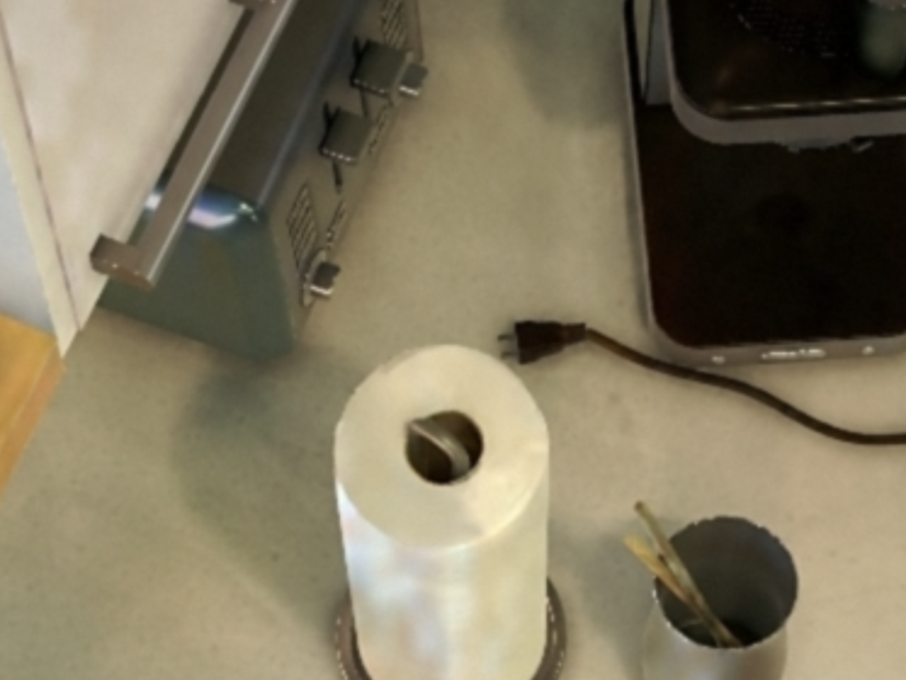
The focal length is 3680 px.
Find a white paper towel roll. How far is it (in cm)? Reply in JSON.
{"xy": [433, 593], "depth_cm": 200.0}
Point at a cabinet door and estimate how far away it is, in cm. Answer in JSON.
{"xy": [142, 44], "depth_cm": 168.3}
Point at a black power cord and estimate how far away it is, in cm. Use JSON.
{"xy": [528, 338], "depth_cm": 228.3}
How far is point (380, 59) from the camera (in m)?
2.204
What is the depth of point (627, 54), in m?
2.335
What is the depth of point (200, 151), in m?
1.747
